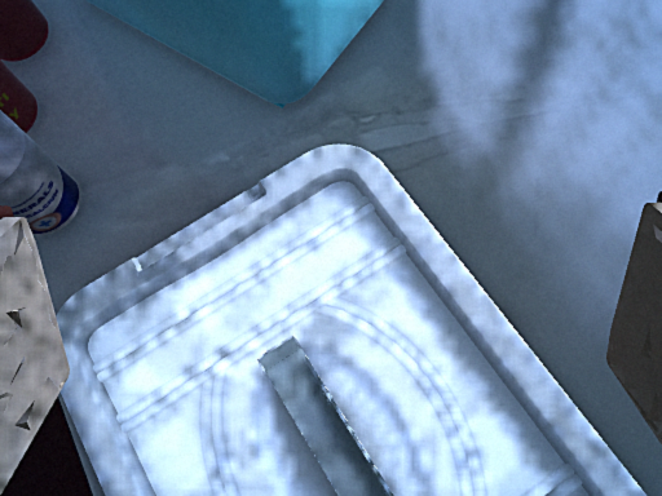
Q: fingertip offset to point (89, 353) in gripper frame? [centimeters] The gripper-frame move from the fingertips to point (89, 353) is 13.7 centimeters to the left, 17.6 centimeters down and 21.5 centimeters forward.
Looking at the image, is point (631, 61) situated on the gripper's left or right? For alignment with point (631, 61), the direction of travel is right.
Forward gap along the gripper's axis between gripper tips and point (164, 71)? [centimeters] Depth-wise, along the approach, point (164, 71) lies in front of the fingers by 37.4 centimeters.
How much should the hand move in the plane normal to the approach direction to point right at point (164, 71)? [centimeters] Aligning the claw with point (164, 71) in the end effector's frame takes 11.5 centimeters to the left and 4.9 centimeters down.
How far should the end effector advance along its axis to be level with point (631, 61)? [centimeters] The approach depth from the fingertips to point (631, 61) is about 33.7 centimeters.
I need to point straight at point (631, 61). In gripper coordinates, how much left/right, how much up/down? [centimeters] To center point (631, 61) on the tool axis, the gripper moves 20.1 centimeters to the right and 3.6 centimeters down.
